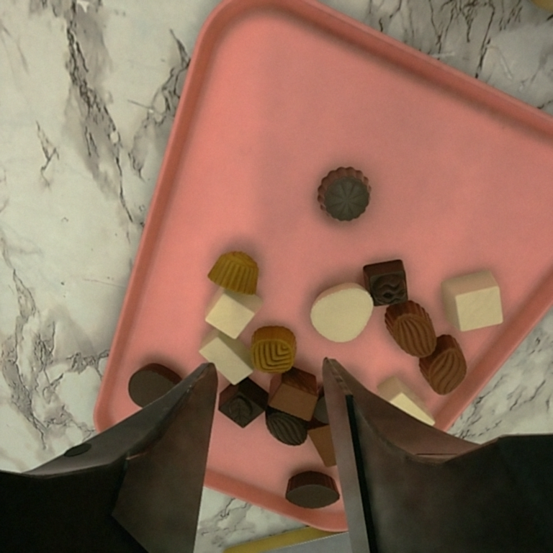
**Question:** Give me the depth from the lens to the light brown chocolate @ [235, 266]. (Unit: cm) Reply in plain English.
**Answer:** From the viewpoint of this photo, the light brown chocolate @ [235, 266] is 19.2 centimeters away.

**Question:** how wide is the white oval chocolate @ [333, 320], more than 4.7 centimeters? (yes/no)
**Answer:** no

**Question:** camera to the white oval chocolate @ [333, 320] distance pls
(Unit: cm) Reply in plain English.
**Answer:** The distance from the camera to the white oval chocolate @ [333, 320] is 20.6 centimeters.

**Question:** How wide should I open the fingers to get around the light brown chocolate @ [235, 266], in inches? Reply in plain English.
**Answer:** Edge to edge, the light brown chocolate @ [235, 266] spans 1.0 inches.

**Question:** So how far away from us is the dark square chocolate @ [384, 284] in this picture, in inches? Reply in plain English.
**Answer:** The dark square chocolate @ [384, 284] appears at a camera distance of 7.5 inches.

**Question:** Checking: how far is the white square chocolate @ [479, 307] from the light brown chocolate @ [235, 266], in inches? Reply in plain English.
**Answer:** The white square chocolate @ [479, 307] and the light brown chocolate @ [235, 266] sit about 5.3 inches from each other.

